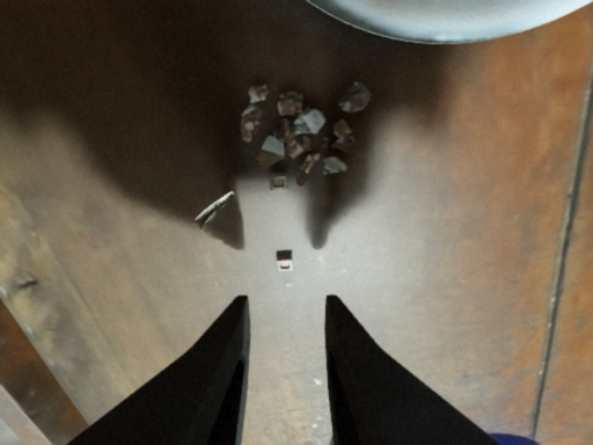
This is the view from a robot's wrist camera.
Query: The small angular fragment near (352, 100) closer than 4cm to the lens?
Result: no
